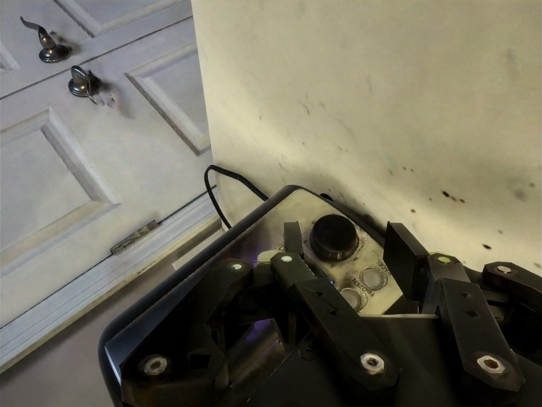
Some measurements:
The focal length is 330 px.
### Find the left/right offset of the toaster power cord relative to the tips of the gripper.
Left by 10.4 centimeters.

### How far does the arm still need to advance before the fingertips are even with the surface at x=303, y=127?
Around 8.3 centimeters.

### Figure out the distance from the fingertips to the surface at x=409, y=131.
Around 6.5 centimeters.

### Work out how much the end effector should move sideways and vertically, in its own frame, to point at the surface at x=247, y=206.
Left by 6.8 centimeters and down by 7.0 centimeters.

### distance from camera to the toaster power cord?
Around 41.3 centimeters.

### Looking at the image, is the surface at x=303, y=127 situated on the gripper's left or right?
Left.

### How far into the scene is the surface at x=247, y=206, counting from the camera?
Around 43.4 centimeters.

